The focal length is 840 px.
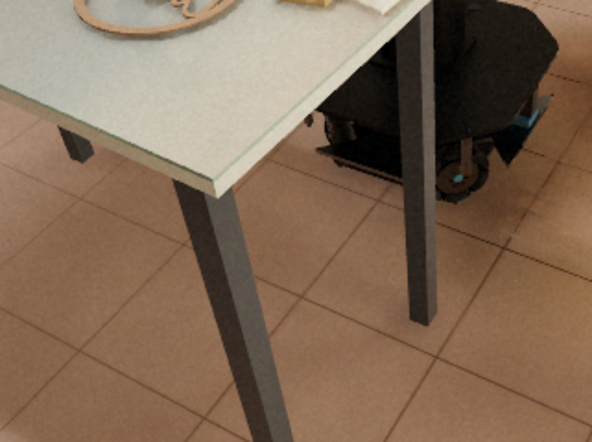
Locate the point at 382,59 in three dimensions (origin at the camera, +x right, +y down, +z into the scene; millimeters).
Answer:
(183, -342, 1746)

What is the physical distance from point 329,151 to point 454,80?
30.3 cm

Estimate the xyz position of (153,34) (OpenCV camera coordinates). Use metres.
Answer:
(-0.154, -0.206, 0.930)

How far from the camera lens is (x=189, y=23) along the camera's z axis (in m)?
0.93

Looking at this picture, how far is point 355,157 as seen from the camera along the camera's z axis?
5.712 feet

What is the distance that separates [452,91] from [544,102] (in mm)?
264

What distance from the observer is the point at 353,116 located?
1645 millimetres

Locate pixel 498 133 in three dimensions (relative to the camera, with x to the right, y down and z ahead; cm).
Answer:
(43.1, -18.6, 173.7)

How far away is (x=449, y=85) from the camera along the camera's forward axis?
1678 mm

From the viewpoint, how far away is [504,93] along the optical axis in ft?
5.38

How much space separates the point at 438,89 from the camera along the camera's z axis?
1.67 meters

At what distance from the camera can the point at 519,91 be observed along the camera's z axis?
1.64 metres

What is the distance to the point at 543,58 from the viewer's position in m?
1.71

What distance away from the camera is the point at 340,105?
1674mm
